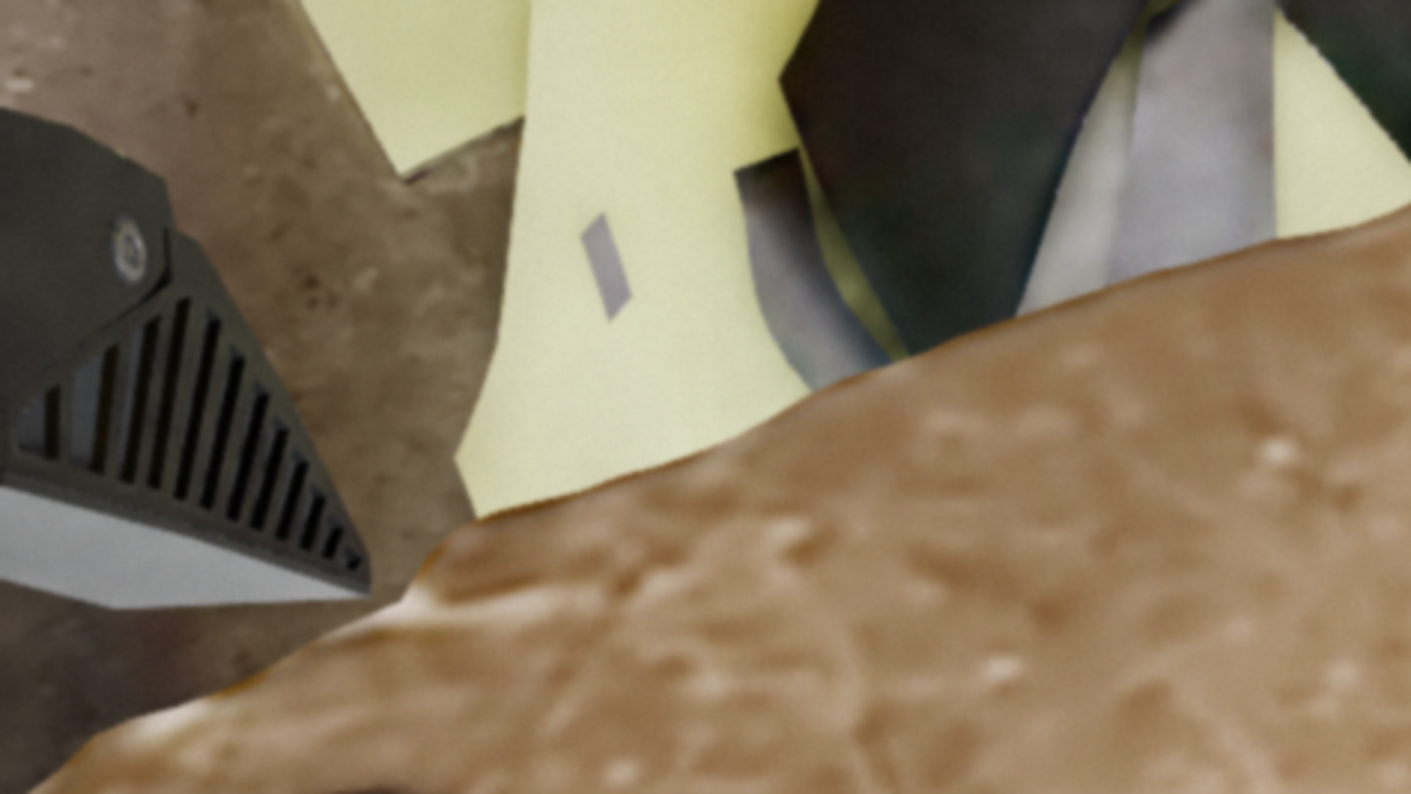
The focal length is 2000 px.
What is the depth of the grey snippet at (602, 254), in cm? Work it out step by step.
True size ≈ 4.3 cm
Endpoints: (592, 224), (620, 306)
Size in the image = √((620 - 592)² + (306 - 224)²) = 87 px
Distance from the camera = focal length × true size / size in the image = 2000 × 4.3 / 87 = 98.9 cm
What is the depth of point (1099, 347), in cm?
26.9
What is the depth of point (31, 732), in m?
1.002
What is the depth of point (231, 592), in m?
0.196
